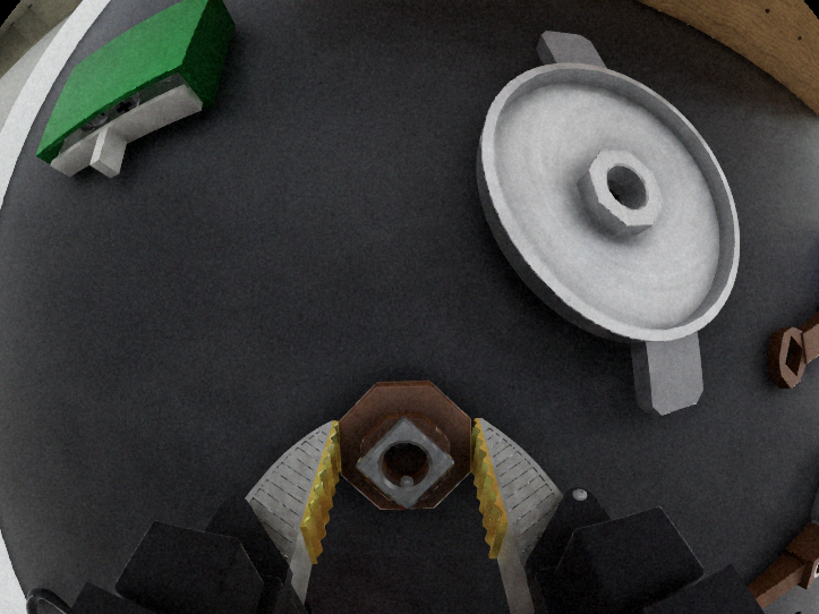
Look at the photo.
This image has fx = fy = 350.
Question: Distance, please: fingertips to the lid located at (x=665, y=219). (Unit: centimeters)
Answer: About 13.4 centimeters from the lid located at (x=665, y=219).

